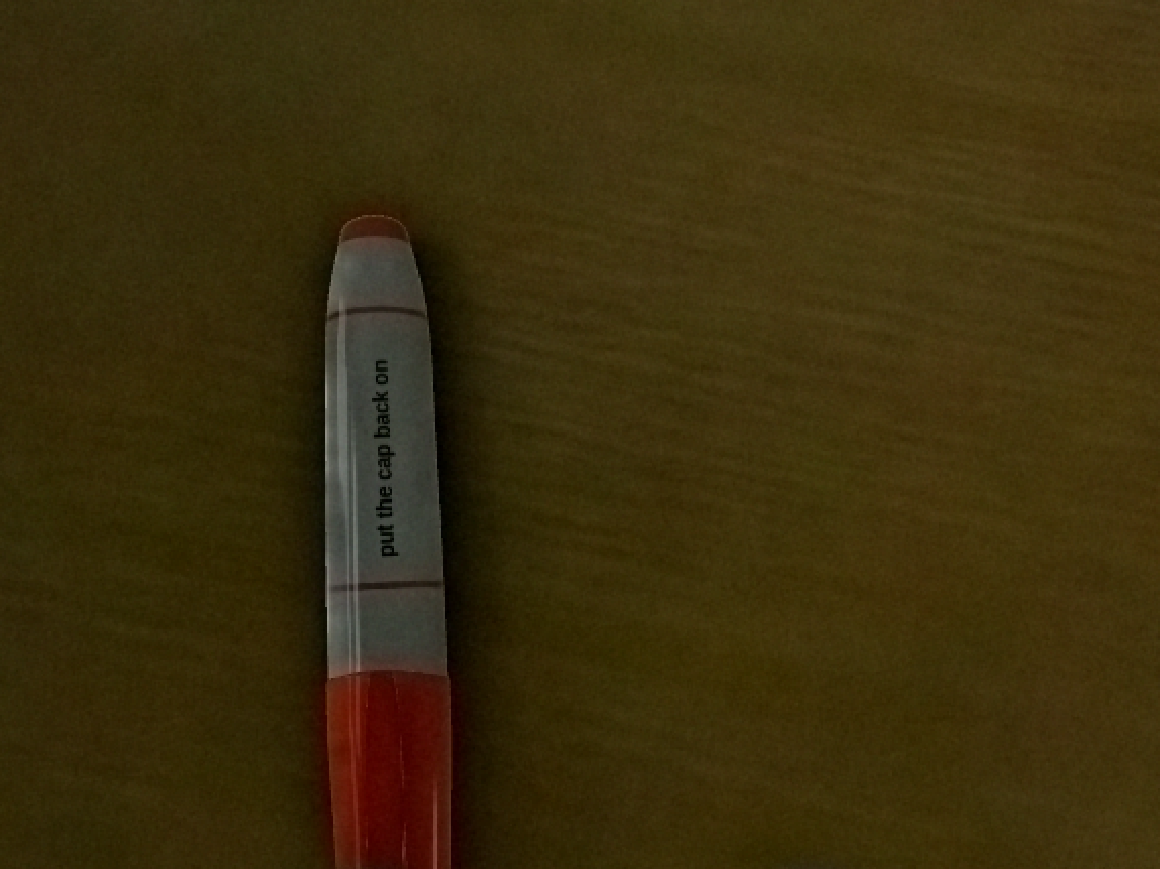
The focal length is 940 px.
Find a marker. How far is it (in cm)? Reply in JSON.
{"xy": [368, 417], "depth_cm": 17.0}
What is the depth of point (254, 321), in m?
0.19
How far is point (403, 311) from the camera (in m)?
0.17
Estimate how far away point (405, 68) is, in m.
0.19
